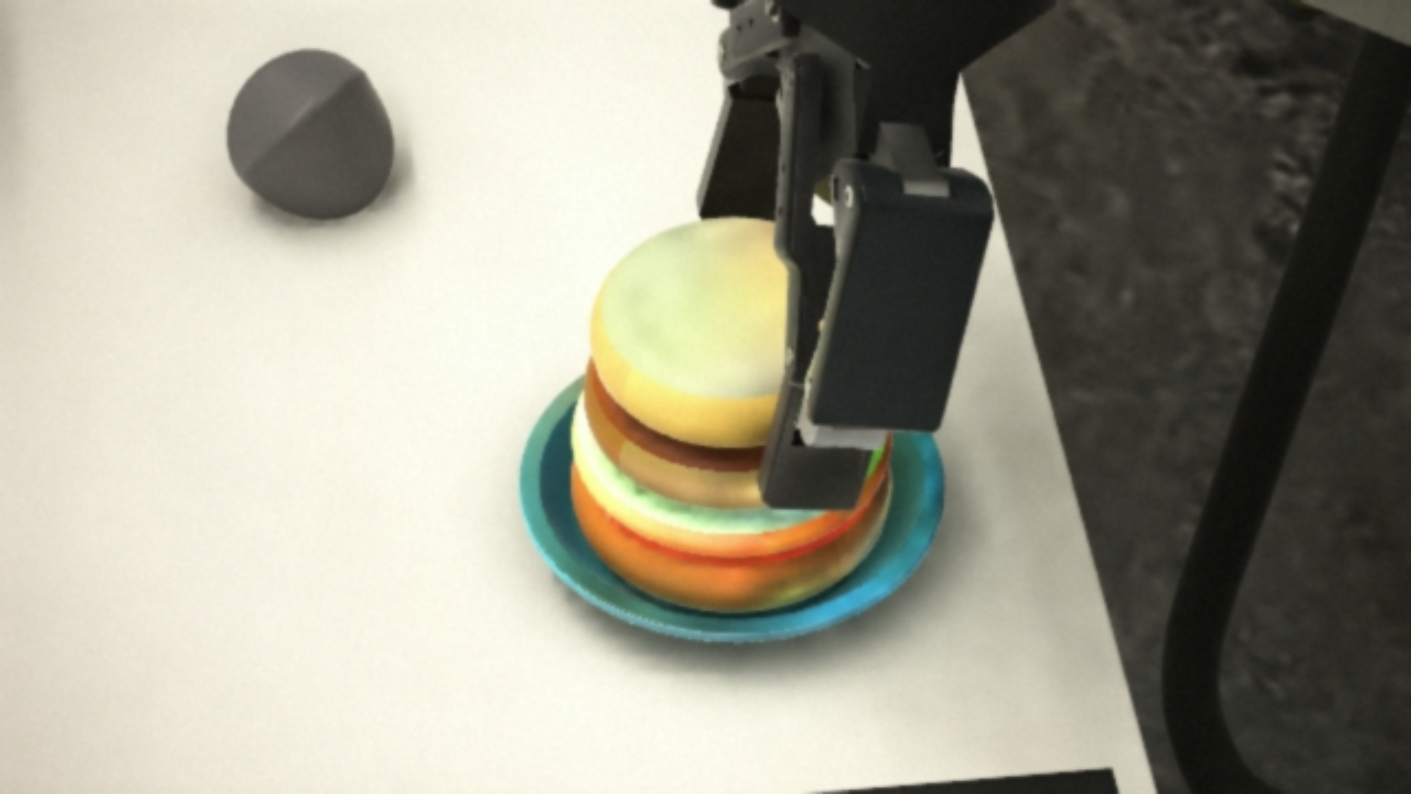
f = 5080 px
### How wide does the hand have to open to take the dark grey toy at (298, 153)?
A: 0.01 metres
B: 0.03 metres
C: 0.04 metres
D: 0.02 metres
C

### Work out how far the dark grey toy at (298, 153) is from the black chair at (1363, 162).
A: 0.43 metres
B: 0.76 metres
B

